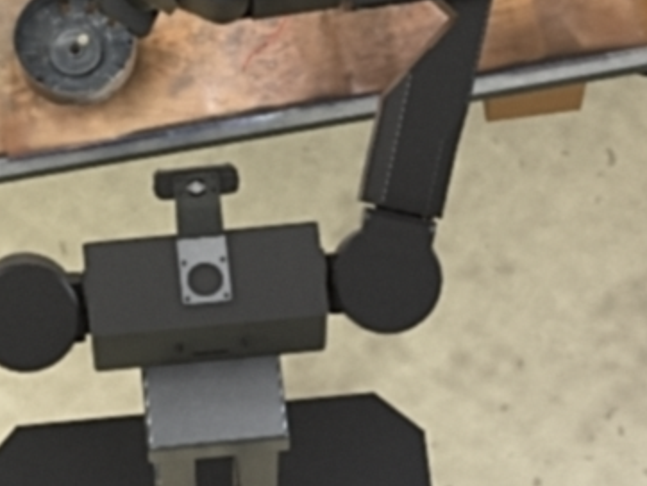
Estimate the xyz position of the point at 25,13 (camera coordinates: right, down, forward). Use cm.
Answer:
(-34.4, -26.6, 454.1)

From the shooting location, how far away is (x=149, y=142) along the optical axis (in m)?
4.543

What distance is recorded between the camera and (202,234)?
14.090 ft

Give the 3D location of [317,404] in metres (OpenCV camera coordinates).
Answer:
(-0.008, 0.217, 5.285)

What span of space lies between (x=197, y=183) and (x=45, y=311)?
0.217m

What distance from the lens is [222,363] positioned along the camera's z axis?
4.370 m

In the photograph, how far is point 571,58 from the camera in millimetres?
4575

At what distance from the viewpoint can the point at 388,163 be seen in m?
4.309

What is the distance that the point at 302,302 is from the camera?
4.274 meters

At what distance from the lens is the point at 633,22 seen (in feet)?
15.066

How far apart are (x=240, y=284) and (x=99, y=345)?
168mm

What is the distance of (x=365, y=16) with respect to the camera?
4590 mm
